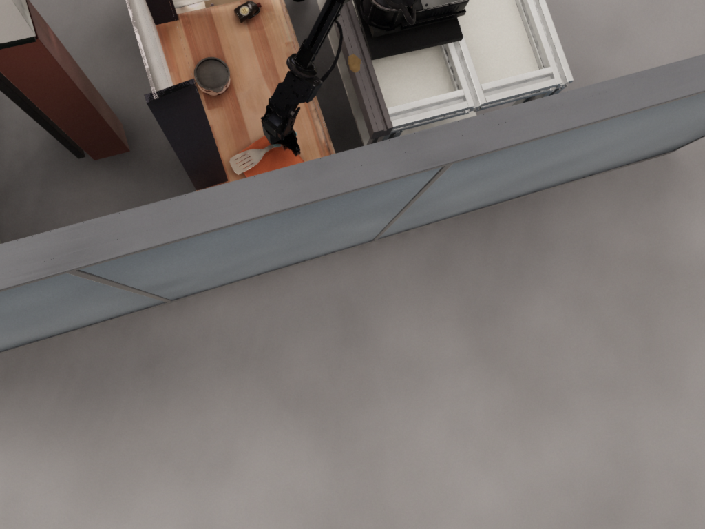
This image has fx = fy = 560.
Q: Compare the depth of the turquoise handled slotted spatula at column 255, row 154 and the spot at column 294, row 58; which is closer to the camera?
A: The spot at column 294, row 58.
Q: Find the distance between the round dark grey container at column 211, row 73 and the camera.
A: 1.07 meters.
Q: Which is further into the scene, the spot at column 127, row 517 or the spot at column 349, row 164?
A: The spot at column 127, row 517.
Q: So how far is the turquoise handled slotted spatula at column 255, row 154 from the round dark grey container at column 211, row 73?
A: 0.18 meters.
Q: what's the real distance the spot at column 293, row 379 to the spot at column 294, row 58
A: 0.96 meters.
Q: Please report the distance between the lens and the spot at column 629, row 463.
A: 1.65 meters.
